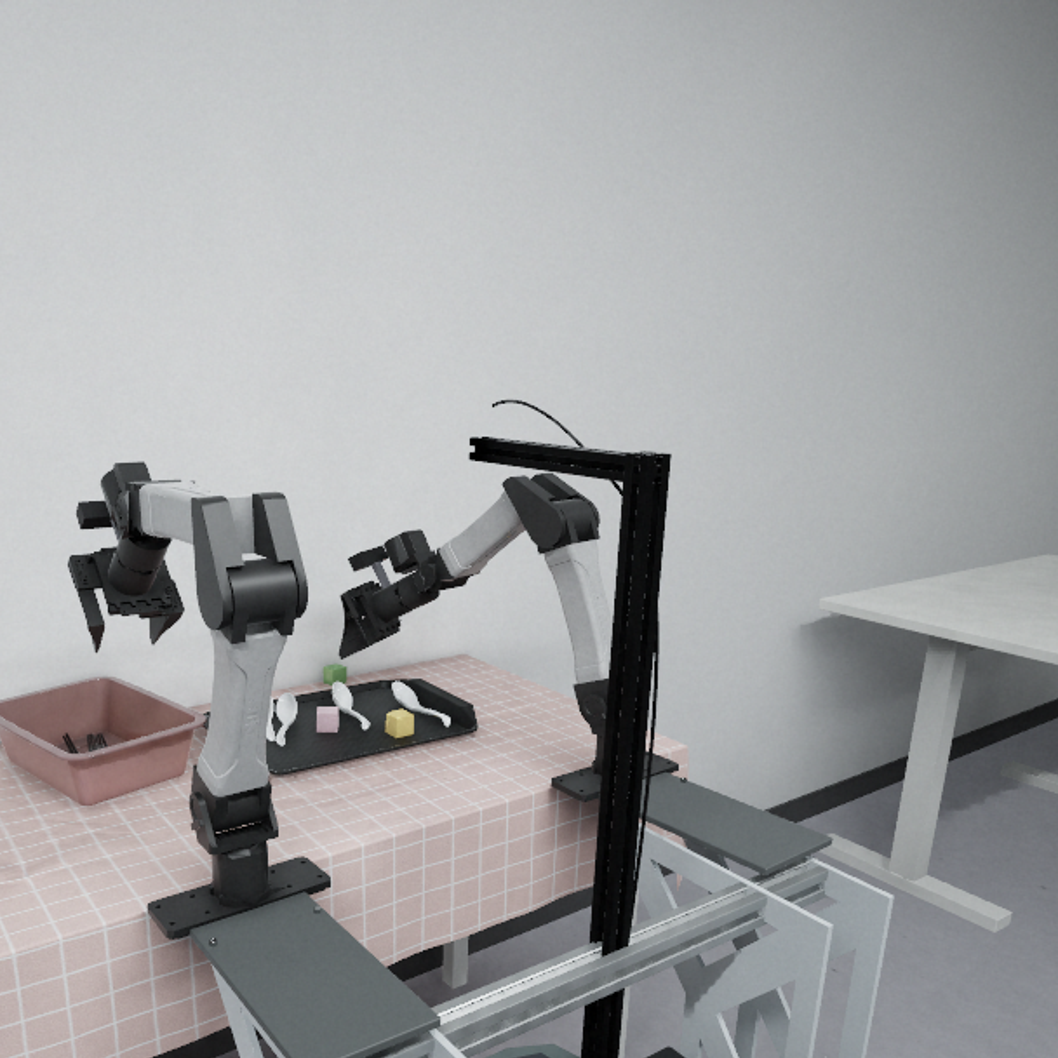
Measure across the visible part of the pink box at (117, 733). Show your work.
True size: about 29.6 cm
Edge pixels: (10, 761), (201, 713)
Size in pixels = sqrt((201 - 10)^2 + (761 - 713)^2) = 197 px
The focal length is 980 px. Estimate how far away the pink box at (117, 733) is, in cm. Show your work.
Distance from the camera = focal length * true size / size in pixels = 980 * 29.6 / 197 = 147.2 cm
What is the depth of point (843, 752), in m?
3.007
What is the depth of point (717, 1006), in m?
1.233
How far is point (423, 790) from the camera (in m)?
1.395
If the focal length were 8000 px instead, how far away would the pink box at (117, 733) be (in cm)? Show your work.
Distance from the camera = focal length * true size / size in pixels = 8000 * 29.6 / 197 = 1202.0 cm
